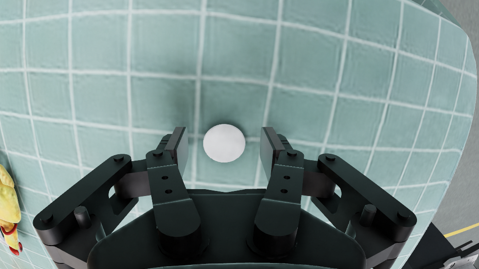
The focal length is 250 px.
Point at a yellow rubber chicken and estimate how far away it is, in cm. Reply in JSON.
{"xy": [2, 189], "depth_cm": 16.1}
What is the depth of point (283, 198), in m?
0.07
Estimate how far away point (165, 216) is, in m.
0.06
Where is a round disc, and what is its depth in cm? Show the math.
Position in the image: (218, 140)
Edges: (203, 143), (245, 143)
Apparent span = 245 - 203 = 42 px
Real span ≈ 2.8 cm
Depth = focal length × real span / apparent span = 250 × 2.8 / 42 = 16.7 cm
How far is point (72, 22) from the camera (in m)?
0.14
